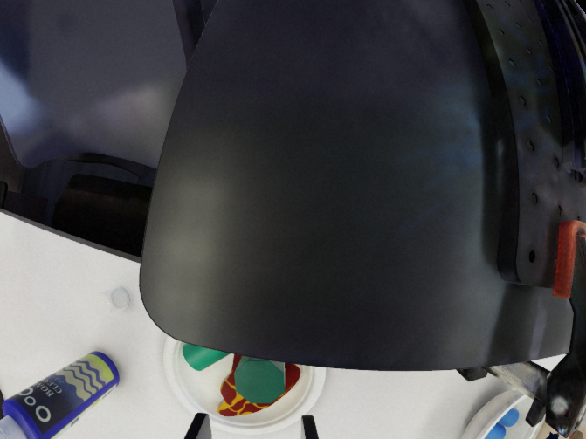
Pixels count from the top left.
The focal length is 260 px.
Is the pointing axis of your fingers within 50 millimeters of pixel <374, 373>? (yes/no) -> no
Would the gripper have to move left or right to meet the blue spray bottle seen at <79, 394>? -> Left for the blue spray bottle seen at <79, 394>.
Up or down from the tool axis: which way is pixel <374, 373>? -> Go down.
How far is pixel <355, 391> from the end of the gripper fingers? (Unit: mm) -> I estimate 147 millimeters.
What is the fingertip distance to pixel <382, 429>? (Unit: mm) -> It measures 200 millimeters.
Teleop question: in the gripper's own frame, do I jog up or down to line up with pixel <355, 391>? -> It's down in the gripper's frame.
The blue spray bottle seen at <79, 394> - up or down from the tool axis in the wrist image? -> Nudge it down.
